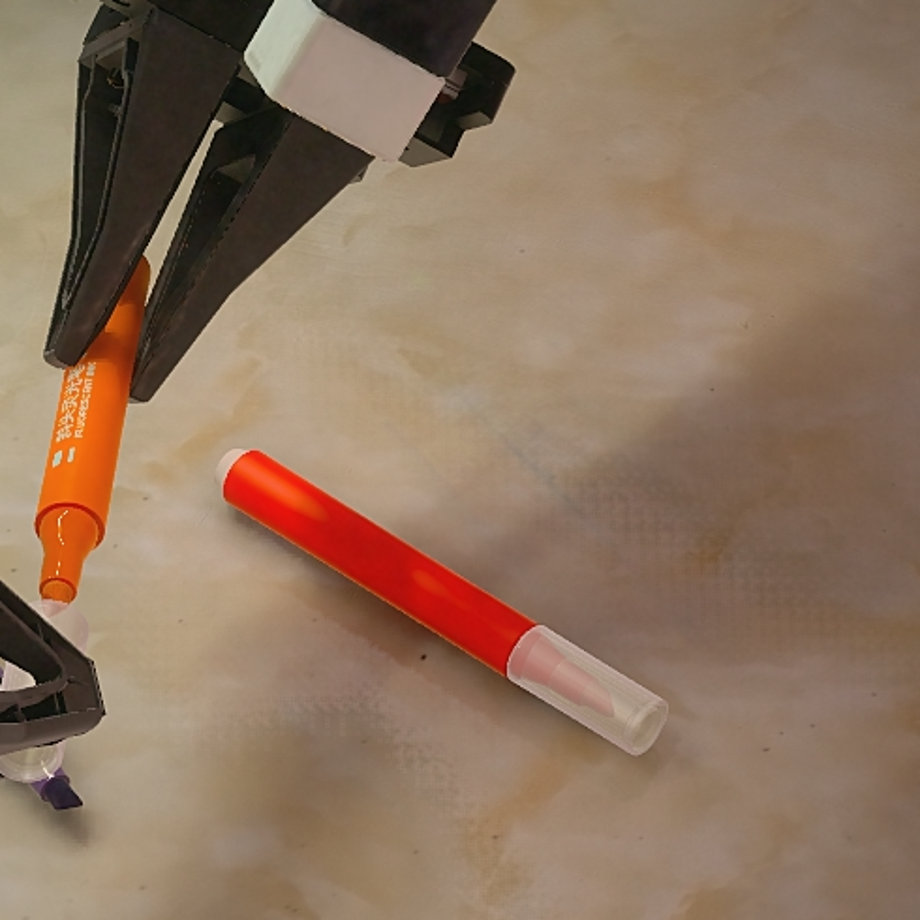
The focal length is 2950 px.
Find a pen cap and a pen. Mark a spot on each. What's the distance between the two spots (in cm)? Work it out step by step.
Pen cap: pixel (607, 710), depth ≈ 67.9 cm
Pen: pixel (352, 549), depth ≈ 71.9 cm
Offset across the image ≈ 6.9 cm
Depth offset = 71.9 - 67.9 = 4.0 cm
Total distance = √(offset across the image² + depth offset²) = √(6.9² + 4.0²) = 8.0 cm
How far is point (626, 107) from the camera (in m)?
0.898
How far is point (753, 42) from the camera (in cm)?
92.8
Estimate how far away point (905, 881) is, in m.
0.658
